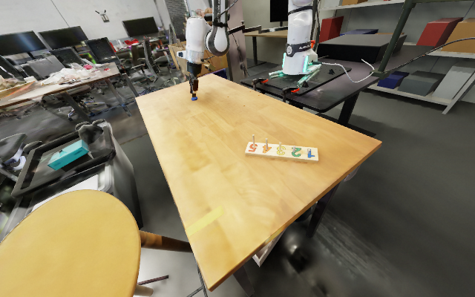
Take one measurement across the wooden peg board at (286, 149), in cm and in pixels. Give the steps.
True size ≈ 21.3 cm
Edge pixels: (247, 144), (317, 153)
Size in pixels = √((317 − 247)² + (153 − 144)²) = 71 px
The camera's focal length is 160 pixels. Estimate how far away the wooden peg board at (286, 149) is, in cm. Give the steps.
Distance from the camera = focal length × true size ÷ size in pixels = 160 × 21.3 ÷ 71 = 48.0 cm
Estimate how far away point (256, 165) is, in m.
0.471
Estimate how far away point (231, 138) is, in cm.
58.8
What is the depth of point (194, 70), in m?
0.795
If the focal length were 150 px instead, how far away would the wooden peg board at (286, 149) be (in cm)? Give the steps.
Distance from the camera = focal length × true size ÷ size in pixels = 150 × 21.3 ÷ 71 = 45.0 cm
